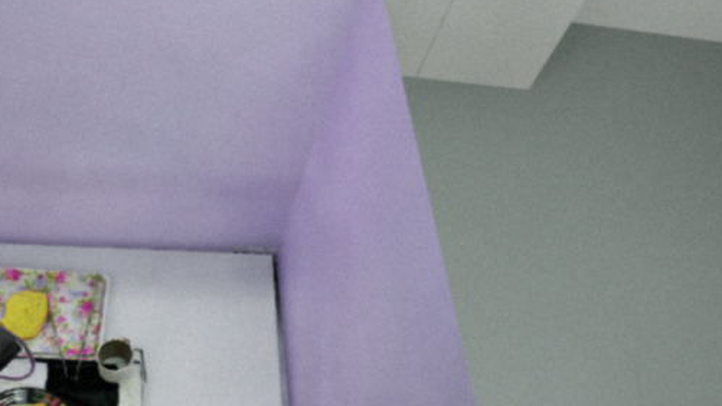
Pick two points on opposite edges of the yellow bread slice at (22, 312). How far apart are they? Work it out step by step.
True span ≈ 9.1 cm
Endpoints: (5, 306), (44, 321)
Span in the image = √((44 − 5)² + (321 − 306)²) = 42 px
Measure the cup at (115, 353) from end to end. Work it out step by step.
True span ≈ 9.2 cm
Endpoints: (115, 338), (115, 381)
Span in the image = 381 − 338 = 43 px
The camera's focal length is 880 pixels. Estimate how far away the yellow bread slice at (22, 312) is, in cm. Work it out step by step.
Distance from the camera = focal length × true span ÷ span in the image = 880 × 9.1 ÷ 42 = 190.7 cm
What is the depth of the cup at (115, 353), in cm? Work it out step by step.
Distance from the camera = focal length × true span ÷ span in the image = 880 × 9.2 ÷ 43 = 188.3 cm
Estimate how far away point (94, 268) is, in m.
2.091
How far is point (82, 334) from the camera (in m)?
1.990
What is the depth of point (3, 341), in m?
1.585
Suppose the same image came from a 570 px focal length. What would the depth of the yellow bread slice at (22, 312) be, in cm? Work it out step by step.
Distance from the camera = focal length × true span ÷ span in the image = 570 × 9.1 ÷ 42 = 123.5 cm
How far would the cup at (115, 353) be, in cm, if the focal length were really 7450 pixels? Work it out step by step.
Distance from the camera = focal length × true span ÷ span in the image = 7450 × 9.2 ÷ 43 = 1594.0 cm
